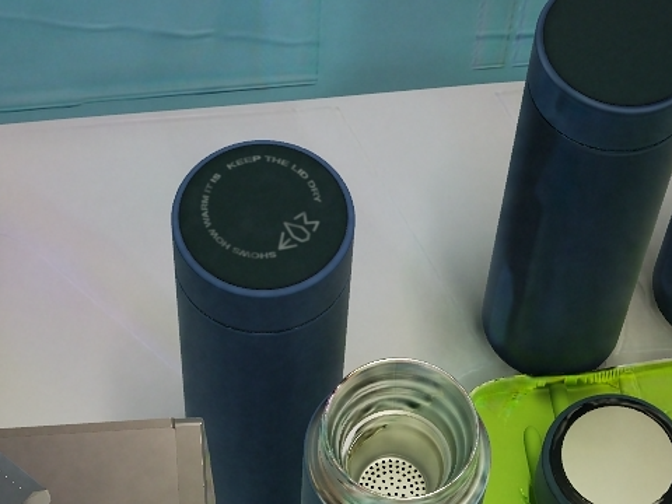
**Question:** For the log: distance between the surface at (88,46) and the dark blue cylinder at (234,268) (inches)?
**Answer:** They're about 11.5 in apart.

**Question:** the camera and the dark blue cylinder at (234,268) less than 10 in apart? (yes/no)
**Answer:** No.

**Question:** How far apart, point to point, are the surface at (417,436) and the surface at (248,287) (inches)?
**Answer:** The distance is about 3.2 in.

**Question:** Which one is deeper in the image, the surface at (417,436) or the surface at (13,35)?
**Answer:** The surface at (13,35), I'd say.

**Question:** Give me the range from the camera to the surface at (248,287). (in inches)
**Answer:** The surface at (248,287) sits about 26.9 in away.

